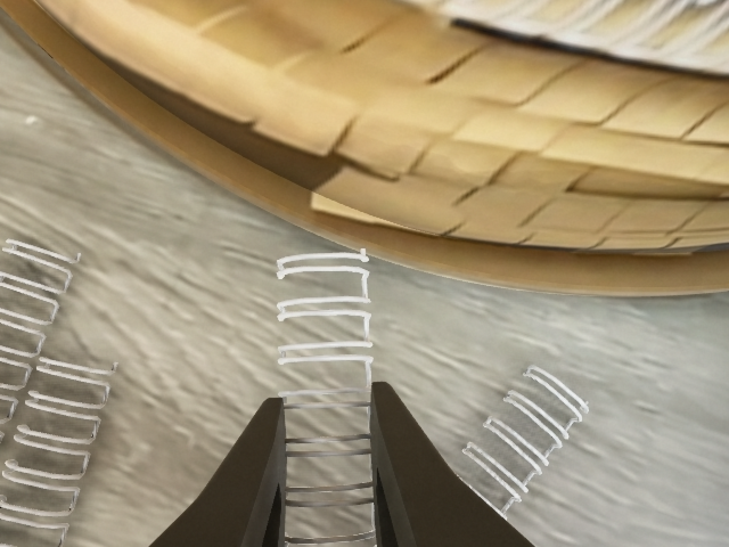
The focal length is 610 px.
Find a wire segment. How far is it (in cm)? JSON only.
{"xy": [295, 301], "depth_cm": 11.5}
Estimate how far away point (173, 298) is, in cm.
16.1
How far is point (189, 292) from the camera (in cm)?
16.2
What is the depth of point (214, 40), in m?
0.12
